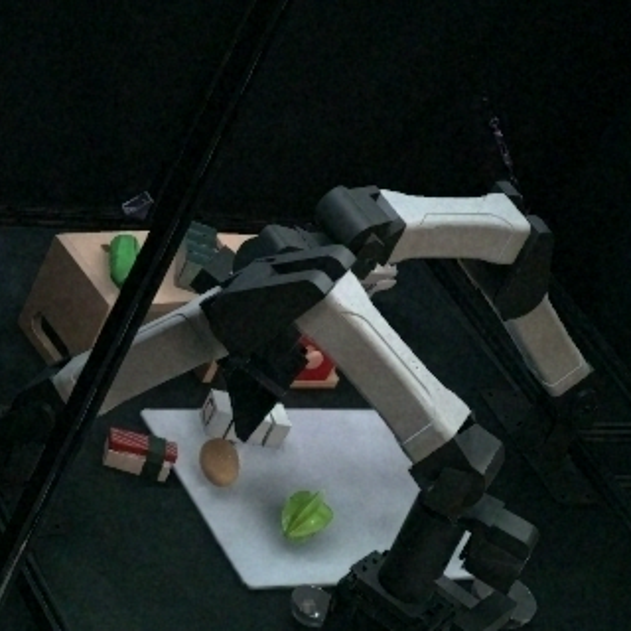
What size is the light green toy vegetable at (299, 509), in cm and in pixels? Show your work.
Actual size ≈ 4.9 cm
Edge pixels: (290, 497), (317, 531)
Size in the image = √((317 − 290)² + (531 − 497)²) = 43 px
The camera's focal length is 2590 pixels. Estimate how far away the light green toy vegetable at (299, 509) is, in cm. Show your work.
Depth = focal length × actual size / size in the image = 2590 × 4.9 / 43 = 295.1 cm
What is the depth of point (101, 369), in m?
2.113
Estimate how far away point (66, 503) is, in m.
2.674
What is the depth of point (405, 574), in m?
2.502
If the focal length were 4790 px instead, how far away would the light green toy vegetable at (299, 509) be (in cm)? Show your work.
Depth = focal length × actual size / size in the image = 4790 × 4.9 / 43 = 545.8 cm
